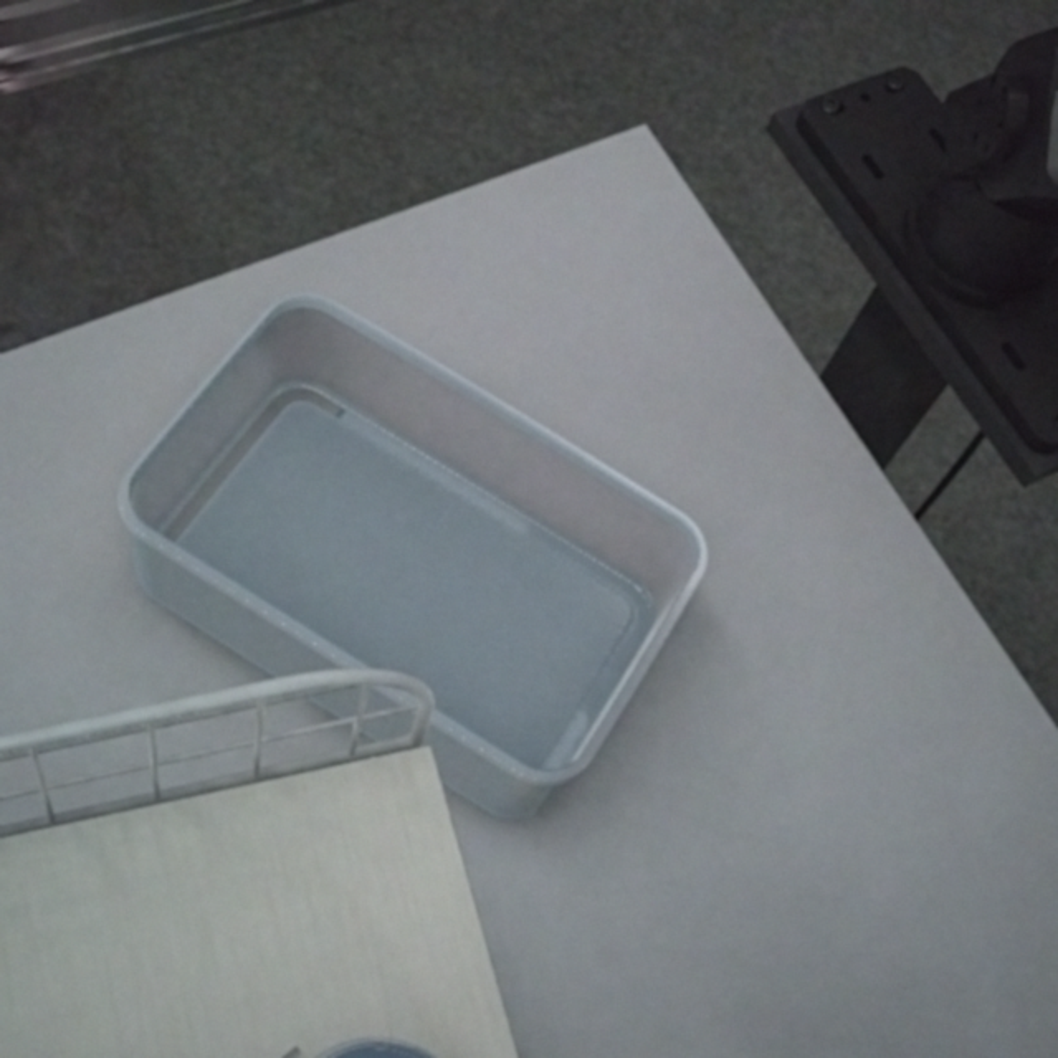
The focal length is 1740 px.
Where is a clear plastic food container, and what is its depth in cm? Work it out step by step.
Location: (514, 538)
Edge pixels: (178, 407), (634, 692)
Span in the image = √((634 − 178)² + (692 − 407)²) = 538 px
Actual span ≈ 19.8 cm
Distance = focal length × actual span / span in the image = 1740 × 19.8 / 538 = 64.0 cm
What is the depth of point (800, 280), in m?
1.585
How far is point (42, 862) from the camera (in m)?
0.406
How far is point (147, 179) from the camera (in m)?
1.505
